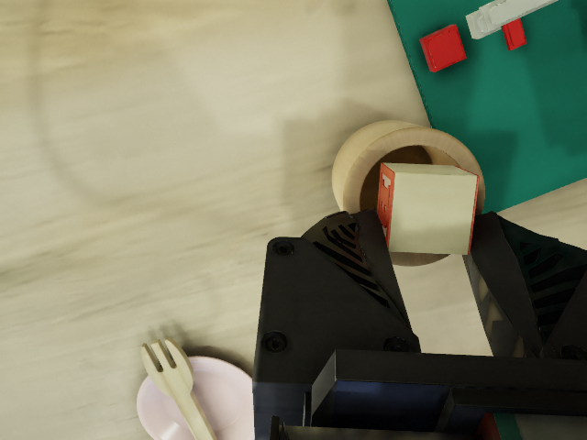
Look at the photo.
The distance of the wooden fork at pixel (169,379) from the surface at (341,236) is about 17.1 cm.
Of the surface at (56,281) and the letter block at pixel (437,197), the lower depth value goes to the letter block at pixel (437,197).
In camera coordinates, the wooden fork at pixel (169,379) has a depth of 29.4 cm.
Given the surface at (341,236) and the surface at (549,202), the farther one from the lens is the surface at (549,202).
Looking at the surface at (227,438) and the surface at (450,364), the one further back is the surface at (227,438).
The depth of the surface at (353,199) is 20.5 cm.
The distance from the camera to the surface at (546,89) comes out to 24.4 cm.
